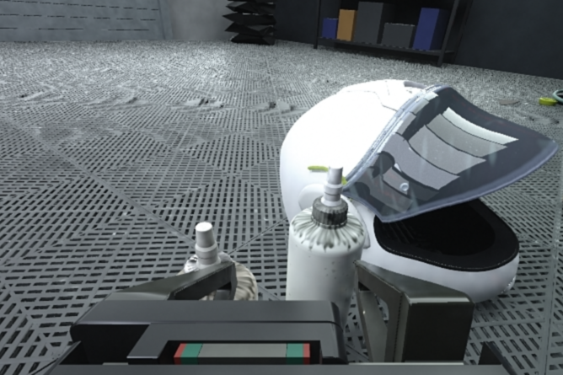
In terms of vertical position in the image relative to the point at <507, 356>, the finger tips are further up.
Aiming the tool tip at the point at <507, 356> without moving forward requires 24 cm right and 19 cm down.
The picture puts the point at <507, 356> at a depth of 35 cm.
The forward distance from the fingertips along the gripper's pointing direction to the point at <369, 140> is 20 cm.
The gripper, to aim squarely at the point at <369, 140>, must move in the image up.
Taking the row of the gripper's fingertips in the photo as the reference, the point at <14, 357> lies below it.
